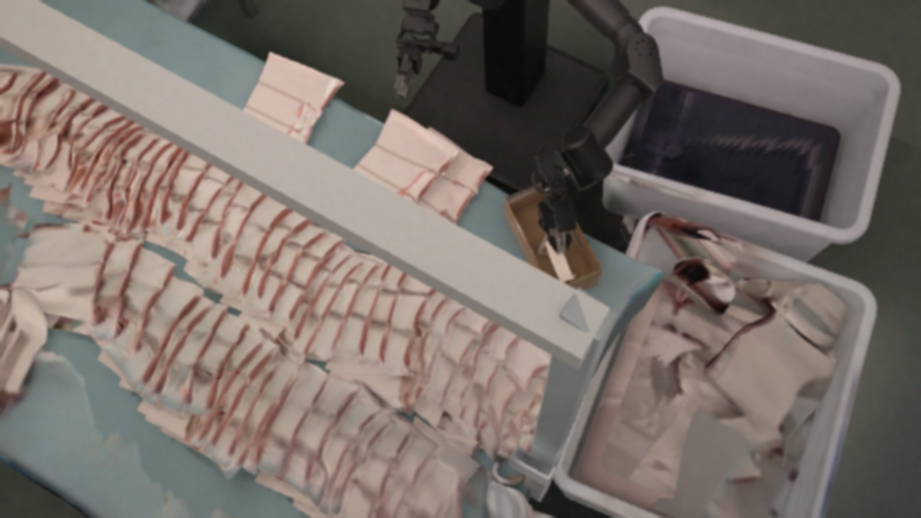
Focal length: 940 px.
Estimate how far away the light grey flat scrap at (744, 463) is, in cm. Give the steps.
Physical span ≈ 30.0 cm
Opposite edges: (683, 445), (794, 479)
Span in the image = sqrt((794 - 683)^2 + (479 - 445)^2) = 116 px
Depth = focal length * physical span / span in the image = 940 * 30.0 / 116 = 243.1 cm
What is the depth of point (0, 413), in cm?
230.9
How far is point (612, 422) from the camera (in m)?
2.659
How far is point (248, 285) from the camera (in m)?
2.337
